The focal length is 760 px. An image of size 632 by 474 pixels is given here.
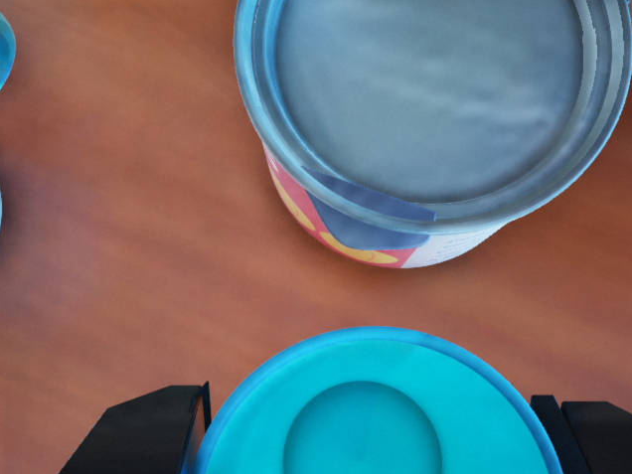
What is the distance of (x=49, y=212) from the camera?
0.18m

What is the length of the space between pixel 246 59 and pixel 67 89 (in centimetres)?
7.5

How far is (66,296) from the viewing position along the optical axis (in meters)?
0.17

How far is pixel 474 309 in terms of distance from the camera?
0.17m

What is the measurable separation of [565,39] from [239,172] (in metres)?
0.08

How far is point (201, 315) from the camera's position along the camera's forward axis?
17.3 centimetres

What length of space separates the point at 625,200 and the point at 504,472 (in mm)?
101

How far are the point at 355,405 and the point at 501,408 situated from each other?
0.05 meters

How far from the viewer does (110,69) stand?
0.601 ft

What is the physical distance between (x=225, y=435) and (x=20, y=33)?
13.7cm

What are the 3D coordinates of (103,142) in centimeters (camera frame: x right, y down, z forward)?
(-5.0, -2.2, 18.0)

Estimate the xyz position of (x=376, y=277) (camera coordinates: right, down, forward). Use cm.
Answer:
(1.4, 0.9, 17.5)

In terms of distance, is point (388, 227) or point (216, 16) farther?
point (216, 16)

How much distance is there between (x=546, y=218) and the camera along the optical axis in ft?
0.58

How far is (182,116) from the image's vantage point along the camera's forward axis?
0.594 ft

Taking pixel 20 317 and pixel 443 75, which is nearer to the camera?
pixel 443 75

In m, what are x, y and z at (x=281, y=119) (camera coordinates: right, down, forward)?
(-0.006, -0.019, 0.125)

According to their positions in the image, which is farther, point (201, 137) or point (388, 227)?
point (201, 137)

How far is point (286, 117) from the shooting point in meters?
0.13

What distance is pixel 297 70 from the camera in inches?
5.12

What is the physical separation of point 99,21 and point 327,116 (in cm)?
8.5
